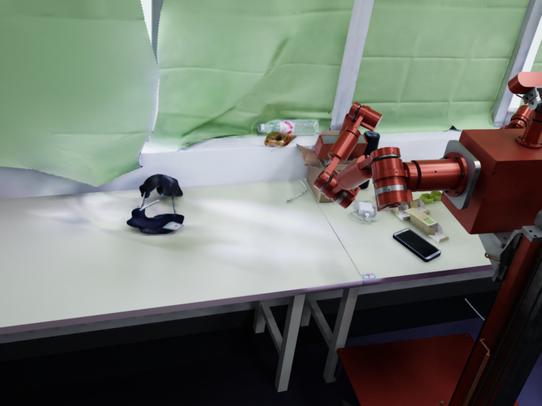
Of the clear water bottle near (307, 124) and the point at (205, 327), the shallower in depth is the clear water bottle near (307, 124).
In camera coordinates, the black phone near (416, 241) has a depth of 1.98m.
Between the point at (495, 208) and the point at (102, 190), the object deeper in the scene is the point at (102, 190).
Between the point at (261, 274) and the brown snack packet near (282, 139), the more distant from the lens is the brown snack packet near (282, 139).
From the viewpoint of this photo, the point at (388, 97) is 2.34m away.
